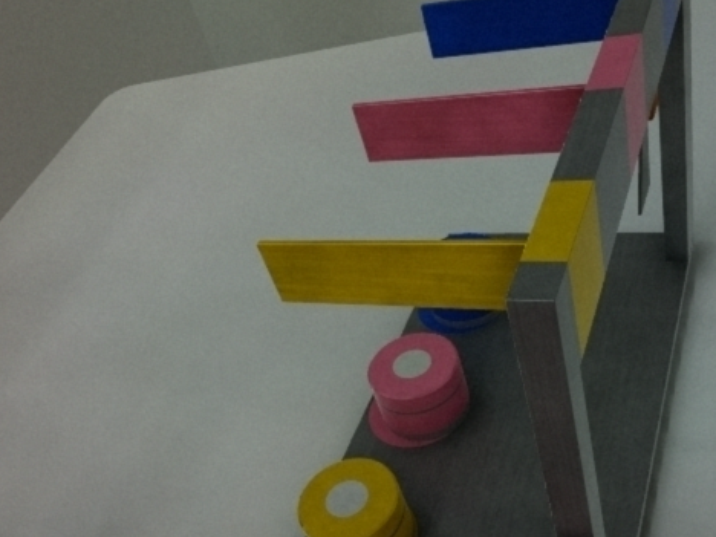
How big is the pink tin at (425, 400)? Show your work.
Actual size ≈ 4.5 cm
Opposite edges: (400, 336), (440, 435)
Size in pixels = sqrt((440 - 400)^2 + (435 - 336)^2) = 107 px
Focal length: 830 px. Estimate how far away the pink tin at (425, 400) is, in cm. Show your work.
Depth = focal length * actual size / size in pixels = 830 * 4.5 / 107 = 34.9 cm
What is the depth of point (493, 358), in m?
0.364
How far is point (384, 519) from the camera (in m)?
0.286
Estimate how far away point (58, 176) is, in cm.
65.6
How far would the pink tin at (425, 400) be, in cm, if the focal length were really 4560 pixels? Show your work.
Depth = focal length * actual size / size in pixels = 4560 * 4.5 / 107 = 191.8 cm
